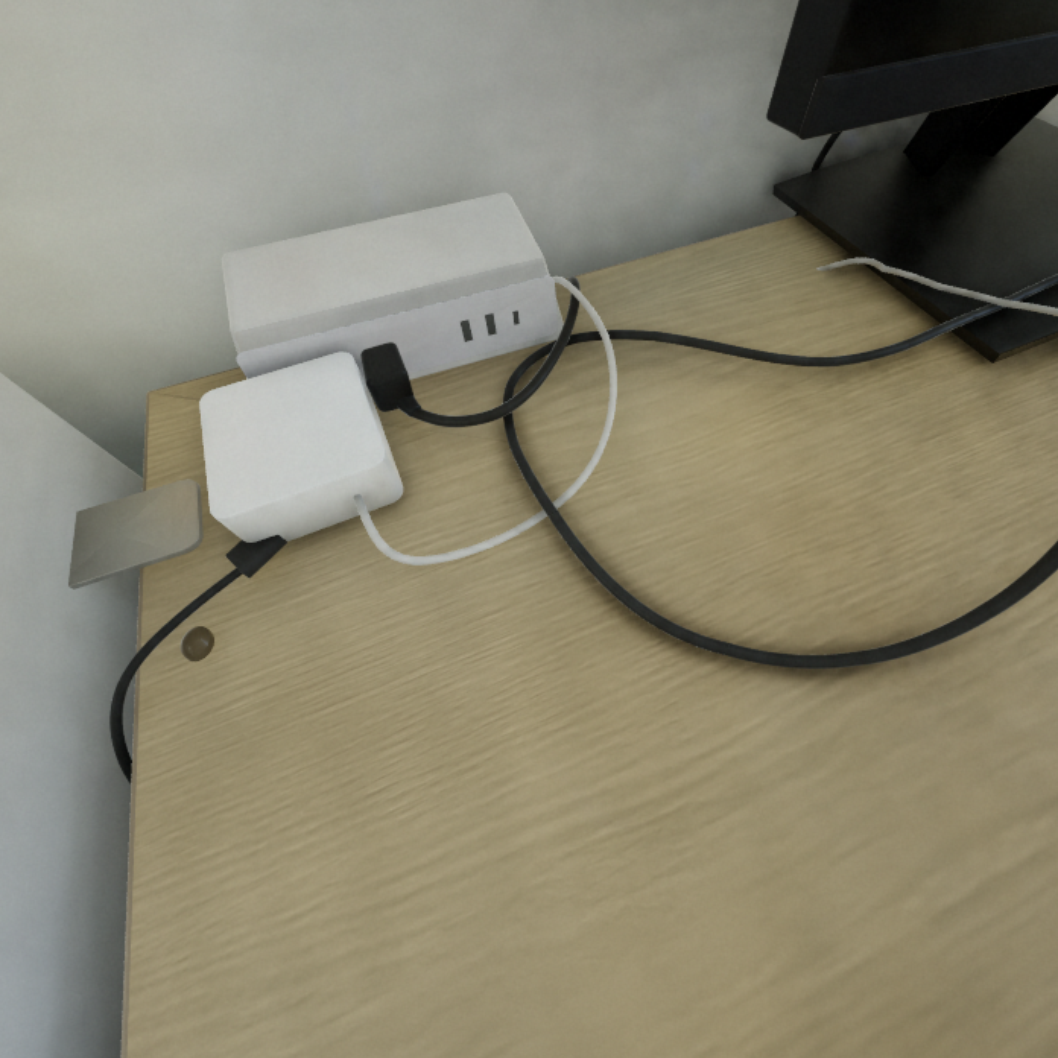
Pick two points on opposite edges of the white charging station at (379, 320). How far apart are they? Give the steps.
Actual span ~ 17.7 cm
Endpoints: (237, 352), (554, 282)
Span in pixels = sqrt((554 - 237)**2 + (352 - 282)**2) = 325 px
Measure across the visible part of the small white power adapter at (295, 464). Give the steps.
Actual span ~ 8.9 cm
Endpoints: (265, 373), (317, 530)
Span in pixels = sqrt((317 - 265)**2 + (530 - 373)**2) = 165 px
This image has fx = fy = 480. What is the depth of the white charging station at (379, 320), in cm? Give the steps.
Depth = focal length * actual span / span in pixels = 480 * 17.7 / 325 = 26.1 cm
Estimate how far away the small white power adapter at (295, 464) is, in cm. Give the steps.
Depth = focal length * actual span / span in pixels = 480 * 8.9 / 165 = 25.9 cm
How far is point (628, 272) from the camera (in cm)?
34.6
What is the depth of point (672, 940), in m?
0.162
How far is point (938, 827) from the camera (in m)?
0.176
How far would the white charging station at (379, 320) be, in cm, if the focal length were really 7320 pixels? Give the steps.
Depth = focal length * actual span / span in pixels = 7320 * 17.7 / 325 = 398.7 cm
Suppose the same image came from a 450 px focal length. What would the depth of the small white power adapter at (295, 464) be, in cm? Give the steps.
Depth = focal length * actual span / span in pixels = 450 * 8.9 / 165 = 24.3 cm
